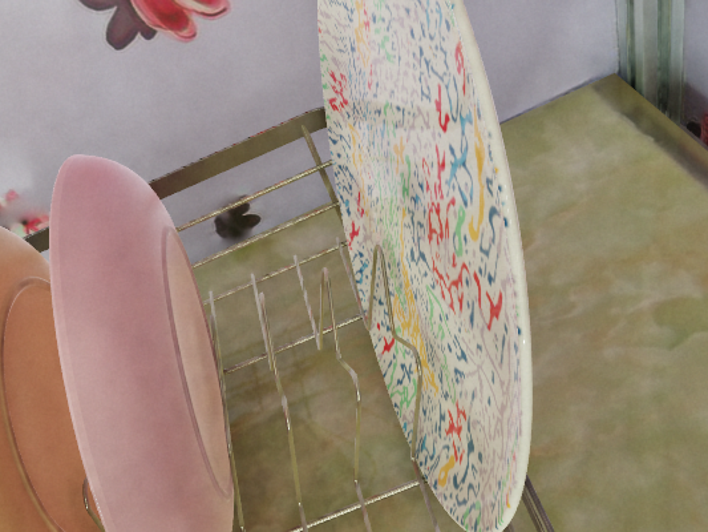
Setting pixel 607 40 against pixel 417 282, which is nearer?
pixel 417 282

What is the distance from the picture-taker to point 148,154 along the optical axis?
0.45m

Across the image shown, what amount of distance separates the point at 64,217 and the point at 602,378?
268mm

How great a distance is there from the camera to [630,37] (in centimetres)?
48.0

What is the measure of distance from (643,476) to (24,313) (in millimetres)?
286

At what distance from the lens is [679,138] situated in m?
0.44

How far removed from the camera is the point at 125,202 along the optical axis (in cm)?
25.5

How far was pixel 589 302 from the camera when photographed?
0.39 meters

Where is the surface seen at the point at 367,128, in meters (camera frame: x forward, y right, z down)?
(0.326, 0.006, -0.065)

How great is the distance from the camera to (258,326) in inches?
17.82

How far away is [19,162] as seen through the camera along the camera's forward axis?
16.81 inches

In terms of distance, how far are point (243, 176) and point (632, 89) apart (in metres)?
0.28

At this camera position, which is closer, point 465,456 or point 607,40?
point 465,456

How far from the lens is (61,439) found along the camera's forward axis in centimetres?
29.8

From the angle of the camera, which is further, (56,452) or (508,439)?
(56,452)

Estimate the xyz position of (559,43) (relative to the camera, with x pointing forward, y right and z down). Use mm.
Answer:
(475, 142, -153)

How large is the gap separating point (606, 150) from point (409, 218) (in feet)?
0.78
